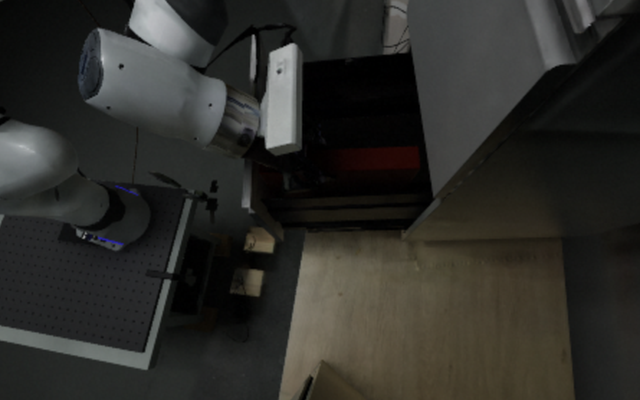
(1) What distance is there between the spot at pixel 170,262 and the spot at pixel 222,281, in mm?
Solution: 912 mm.
(2) what depth is the spot at pixel 475,58 at
Measure in mm.
Solution: 317 mm.
(3) Judge whether the spot at pixel 587,189 lies more than 1000 mm away from the camera.
Solution: No.
